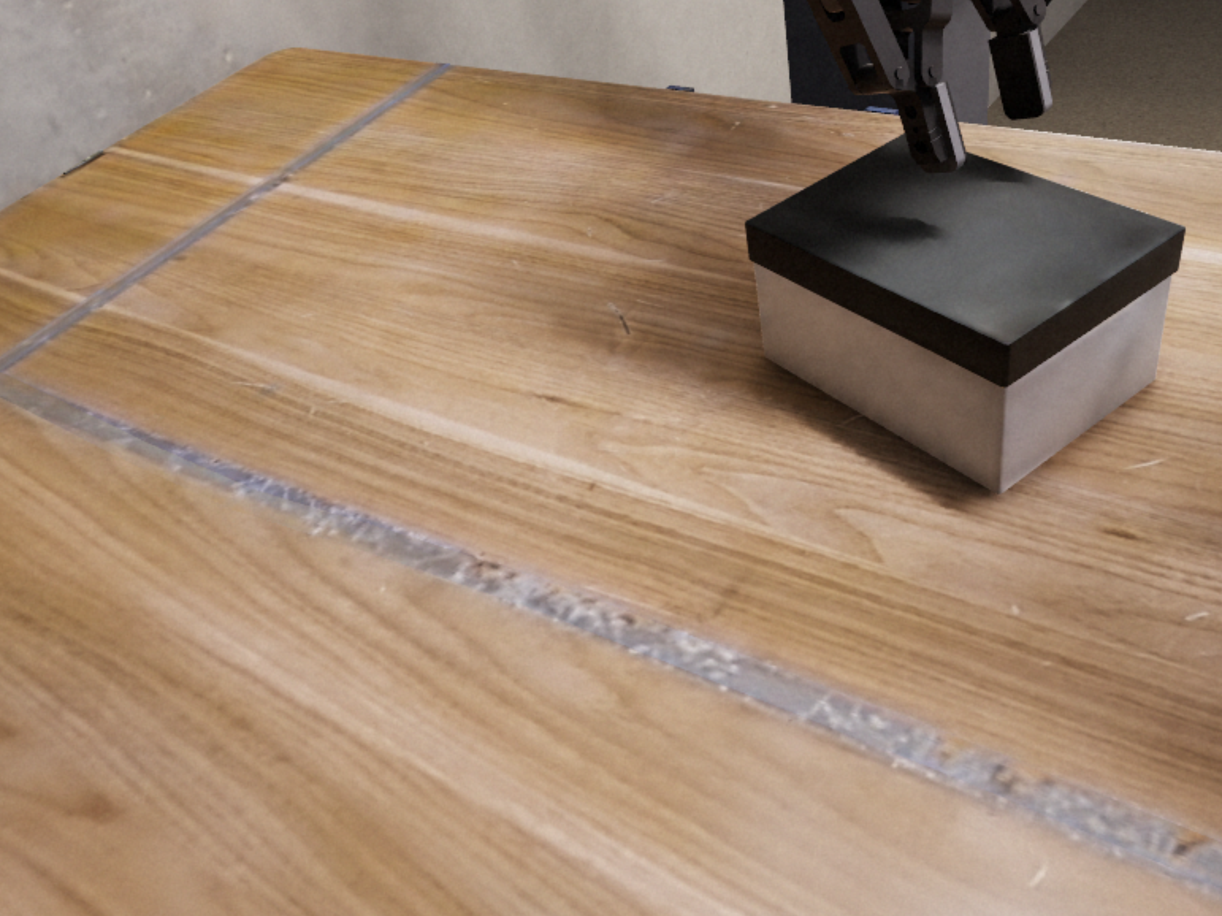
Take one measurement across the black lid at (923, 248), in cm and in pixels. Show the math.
Physical size ≈ 16.7 cm
Endpoints: (783, 200), (1114, 313)
Apparent size = √((1114 - 783)² + (313 - 200)²) = 350 px
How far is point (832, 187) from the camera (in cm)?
57.6
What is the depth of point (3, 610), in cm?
58.3
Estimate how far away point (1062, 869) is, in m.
0.385
